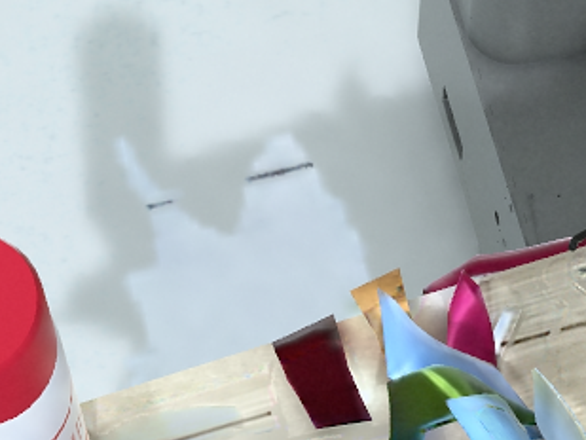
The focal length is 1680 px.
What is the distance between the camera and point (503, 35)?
Roughly 1507 mm.
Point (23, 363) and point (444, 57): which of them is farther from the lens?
The more distant is point (444, 57).
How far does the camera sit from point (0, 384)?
Depth: 657 mm.
